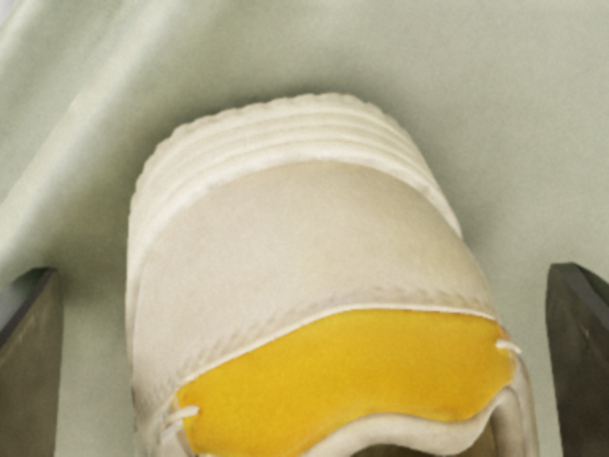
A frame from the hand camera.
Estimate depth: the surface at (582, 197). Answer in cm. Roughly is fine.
19 cm
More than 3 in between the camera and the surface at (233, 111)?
yes
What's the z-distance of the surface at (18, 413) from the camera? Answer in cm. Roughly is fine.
14 cm
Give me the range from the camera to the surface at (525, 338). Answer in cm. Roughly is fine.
21 cm
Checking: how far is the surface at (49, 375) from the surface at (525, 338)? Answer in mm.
101 mm
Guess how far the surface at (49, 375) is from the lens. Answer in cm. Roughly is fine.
16 cm
